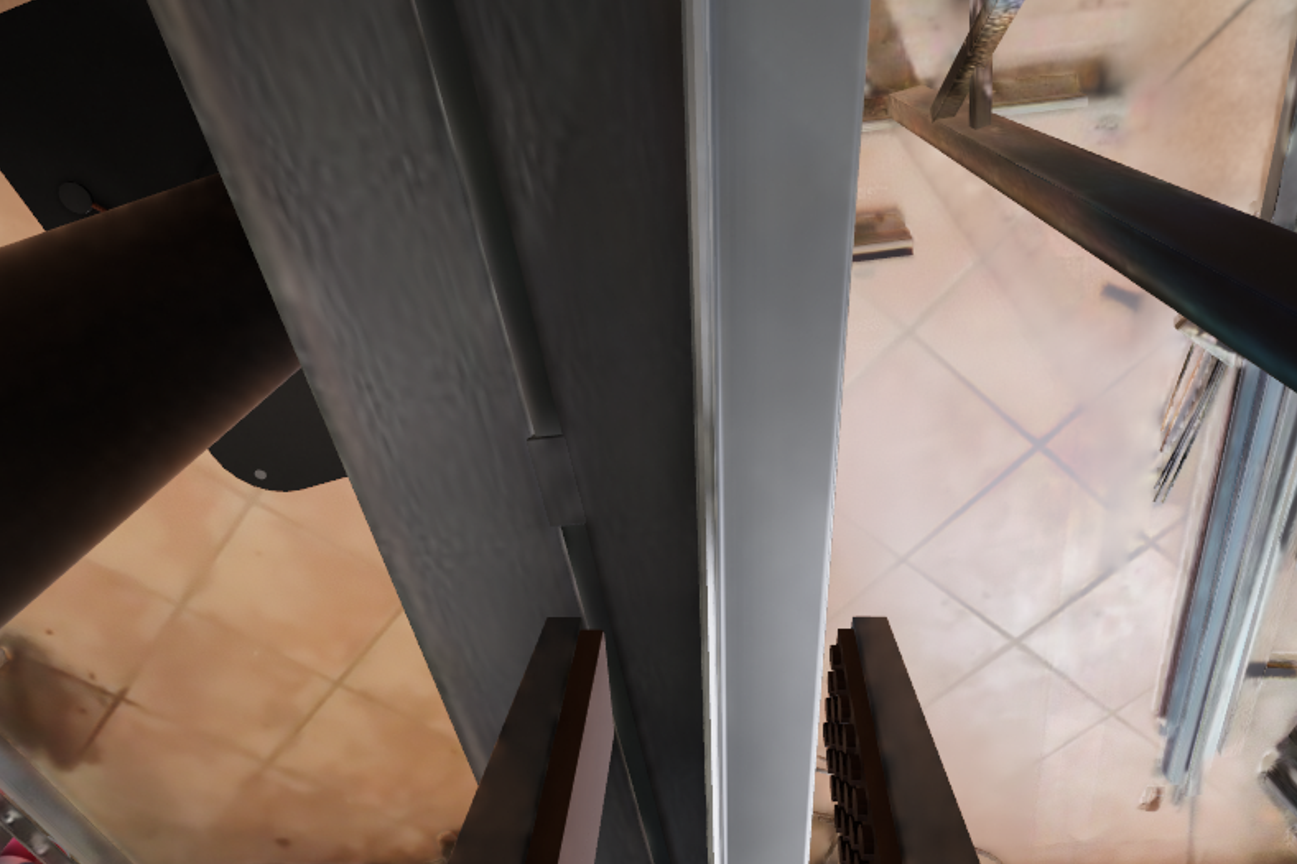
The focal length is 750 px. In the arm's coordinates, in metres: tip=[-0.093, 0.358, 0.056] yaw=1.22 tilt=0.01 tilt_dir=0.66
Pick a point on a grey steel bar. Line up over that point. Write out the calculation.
Grey steel bar: at (776, 48)
Spot straight below the gripper: (718, 550)
Offset right in the image ≈ 0.007 m
Offset up in the image ≈ 0.076 m
Image right, in the arm's axes = (cos(yaw), sin(yaw)) = (cos(1.22), sin(1.22)) = (0.344, 0.939)
Image up, in the arm's axes = (-sin(yaw), cos(yaw)) = (-0.939, 0.344)
Move = offset right × image right + offset up × image up = 0.007 × (0.344, 0.939) + 0.076 × (-0.939, 0.344) = (-0.069, 0.033) m
Target = tip + move = (-0.093, 0.358) + (-0.069, 0.033) = (-0.162, 0.391) m
Length of the move = √((-0.069)² + 0.033²) = 0.076 m
Lined up already (within 0.02 m)? 0.076 ≥ 0.02, so no
